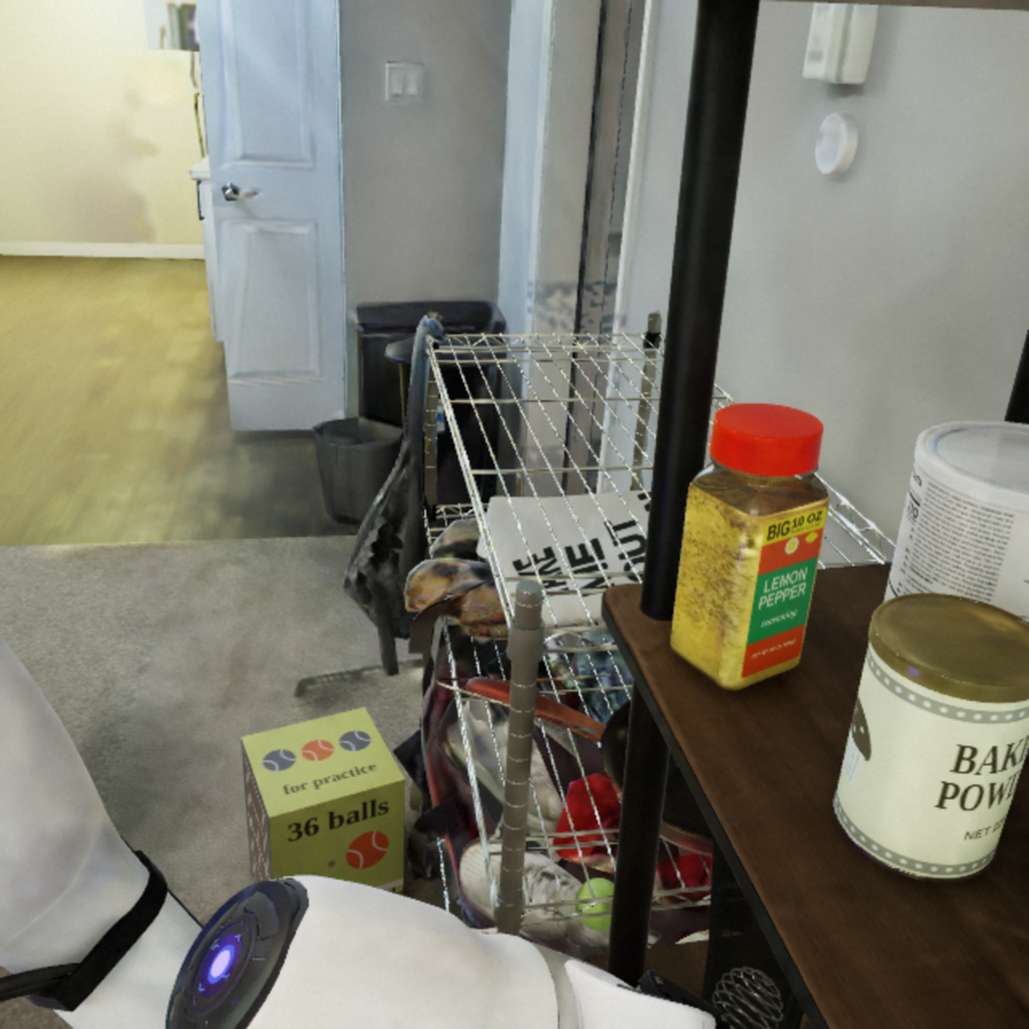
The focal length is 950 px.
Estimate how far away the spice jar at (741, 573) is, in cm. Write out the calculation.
Real size ≈ 7.3 cm
Endpoints: (678, 566), (815, 582)
Size in pixels = √((815 - 678)² + (582 - 566)²) = 138 px
Distance from the camera = focal length · real size / size in pixels = 950 · 7.3 / 138 = 50.3 cm
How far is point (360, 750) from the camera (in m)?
1.613
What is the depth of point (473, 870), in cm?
140.5
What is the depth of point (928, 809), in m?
0.389
